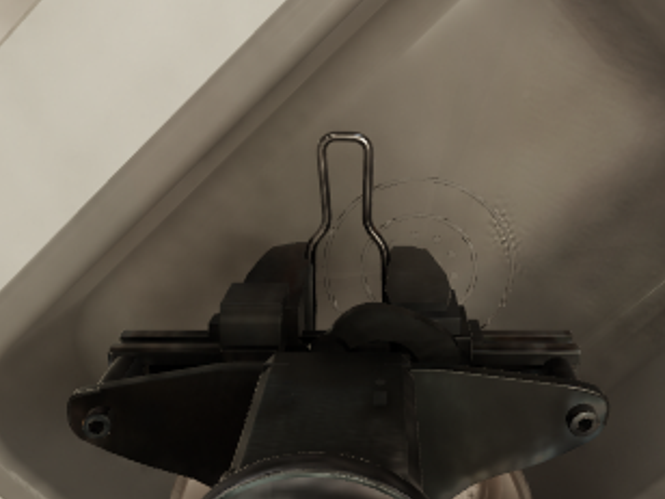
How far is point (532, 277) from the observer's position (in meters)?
0.261

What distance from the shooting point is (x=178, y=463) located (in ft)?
0.490

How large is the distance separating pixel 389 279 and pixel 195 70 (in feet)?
0.242

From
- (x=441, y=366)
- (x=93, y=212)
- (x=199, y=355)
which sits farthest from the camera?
(x=93, y=212)

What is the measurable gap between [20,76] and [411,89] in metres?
0.114

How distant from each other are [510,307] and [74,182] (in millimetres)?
149

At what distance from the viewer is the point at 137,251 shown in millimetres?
258

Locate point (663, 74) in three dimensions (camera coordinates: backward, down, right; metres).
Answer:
(-0.229, -0.055, 0.105)

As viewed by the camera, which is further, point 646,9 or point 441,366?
point 646,9

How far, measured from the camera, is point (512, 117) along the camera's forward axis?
0.242 meters

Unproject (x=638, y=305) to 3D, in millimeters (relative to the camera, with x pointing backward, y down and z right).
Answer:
(-261, 20, 107)

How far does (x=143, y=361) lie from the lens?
0.162 m

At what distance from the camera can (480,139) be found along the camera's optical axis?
24.5cm

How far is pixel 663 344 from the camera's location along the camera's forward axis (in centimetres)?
25.2

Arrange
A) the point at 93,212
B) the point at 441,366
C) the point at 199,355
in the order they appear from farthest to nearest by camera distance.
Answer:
the point at 93,212 > the point at 199,355 > the point at 441,366

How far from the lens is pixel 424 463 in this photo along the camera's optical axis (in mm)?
146

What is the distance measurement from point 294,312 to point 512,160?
11.8 cm

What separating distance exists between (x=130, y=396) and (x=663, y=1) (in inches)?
6.44

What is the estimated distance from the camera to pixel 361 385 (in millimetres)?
132

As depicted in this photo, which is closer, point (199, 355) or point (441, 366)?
point (441, 366)

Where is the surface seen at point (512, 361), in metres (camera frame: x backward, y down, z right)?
(-0.157, 0.023, 0.038)

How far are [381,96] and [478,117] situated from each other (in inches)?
1.28
